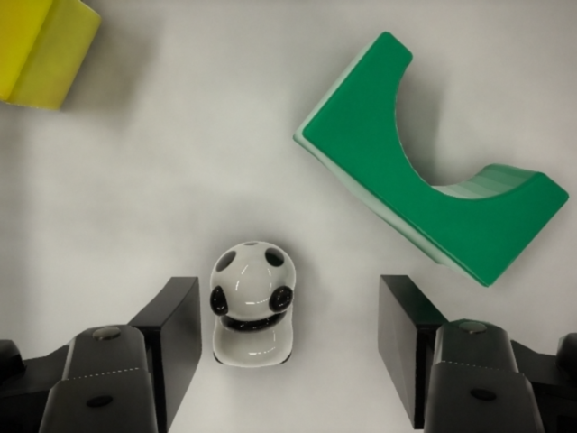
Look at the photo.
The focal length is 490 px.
> Are my fingertips within 30 millimeters of the point at [133, 167]? Answer yes or no.
no
> How much left-right adjustment before the fingers are lined up with the point at [259, 386]? (Unit: millimeters) Count left as positive.
10
> Determine how far the end effector tips are from the point at [140, 127]. (Unit: millimeters)
67
> What's the approach-axis offset to the point at [259, 386] from the fingertips? (Unit: millimeters)
17
